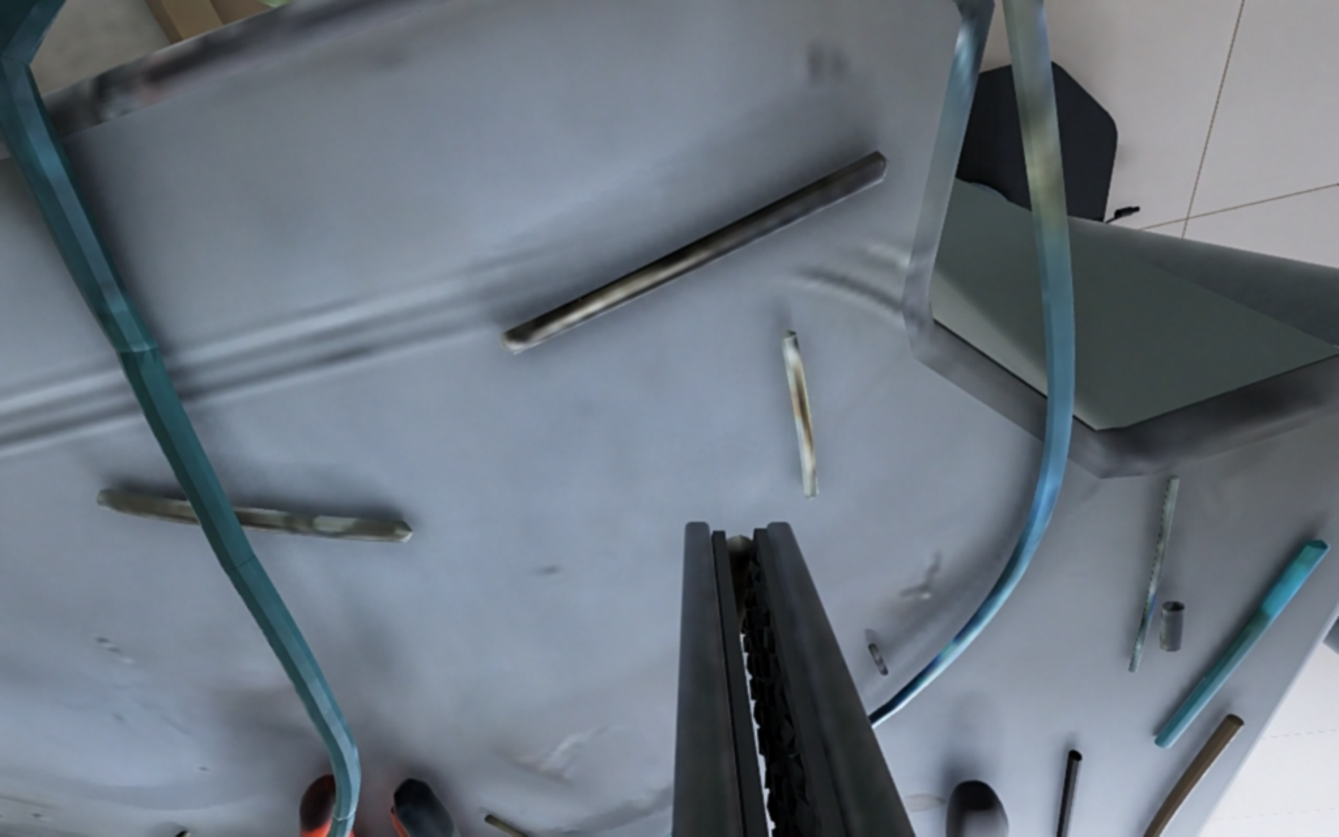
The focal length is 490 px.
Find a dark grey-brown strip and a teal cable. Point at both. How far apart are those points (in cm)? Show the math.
Dark grey-brown strip: pixel (766, 219), depth ≈ 8.2 cm
Teal cable: pixel (75, 216), depth ≈ 8.2 cm
Gap in the image plane ≈ 11.6 cm
Depth gap = 8.2 − 8.2 = 0.0 cm
Total distance = √(gap in the image plane² + depth gap²) = √(11.6² + 0.0²) = 11.6 cm
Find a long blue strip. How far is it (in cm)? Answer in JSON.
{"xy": [1025, 55], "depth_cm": 7.0}
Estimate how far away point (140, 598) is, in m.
0.135
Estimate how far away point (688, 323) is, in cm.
9.6
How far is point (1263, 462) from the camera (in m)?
0.111
